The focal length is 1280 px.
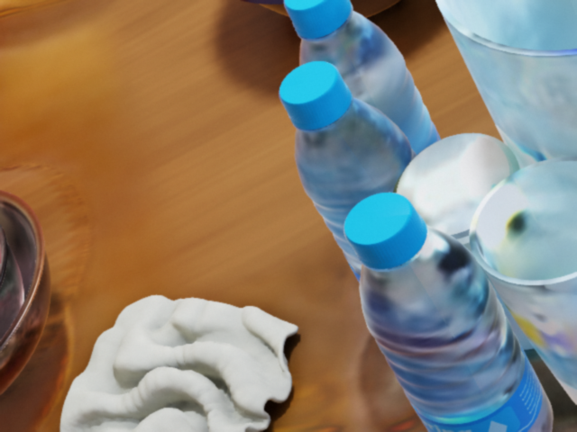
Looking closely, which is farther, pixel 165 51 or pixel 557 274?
pixel 165 51

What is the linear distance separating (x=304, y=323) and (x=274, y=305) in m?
0.027

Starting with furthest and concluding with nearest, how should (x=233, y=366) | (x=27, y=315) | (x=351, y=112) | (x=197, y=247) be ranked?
(x=197, y=247)
(x=27, y=315)
(x=233, y=366)
(x=351, y=112)

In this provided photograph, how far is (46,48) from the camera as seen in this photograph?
1.046 metres

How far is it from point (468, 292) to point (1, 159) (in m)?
0.526

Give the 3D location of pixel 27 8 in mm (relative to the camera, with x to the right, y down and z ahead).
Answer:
(-223, -178, 1098)

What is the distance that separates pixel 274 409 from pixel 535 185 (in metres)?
0.222

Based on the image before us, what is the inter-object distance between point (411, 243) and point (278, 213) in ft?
0.968

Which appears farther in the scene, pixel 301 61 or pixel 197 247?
pixel 197 247

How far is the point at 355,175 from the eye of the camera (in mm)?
611

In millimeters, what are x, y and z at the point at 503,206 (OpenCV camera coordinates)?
(95, -4, 568)

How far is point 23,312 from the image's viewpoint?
0.755 meters

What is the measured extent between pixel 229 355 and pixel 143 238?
0.518ft

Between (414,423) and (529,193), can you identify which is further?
(414,423)

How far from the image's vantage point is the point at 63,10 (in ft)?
3.516

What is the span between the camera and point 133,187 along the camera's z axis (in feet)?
2.907

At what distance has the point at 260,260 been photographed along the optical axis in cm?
79.1

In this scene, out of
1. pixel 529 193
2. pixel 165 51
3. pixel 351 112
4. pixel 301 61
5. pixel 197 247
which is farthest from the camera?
pixel 165 51

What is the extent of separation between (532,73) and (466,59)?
4.7 cm

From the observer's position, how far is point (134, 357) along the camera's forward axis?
744mm

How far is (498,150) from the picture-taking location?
1.965 ft

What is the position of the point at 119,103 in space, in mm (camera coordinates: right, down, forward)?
(-126, -83, 955)

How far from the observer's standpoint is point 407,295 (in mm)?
533
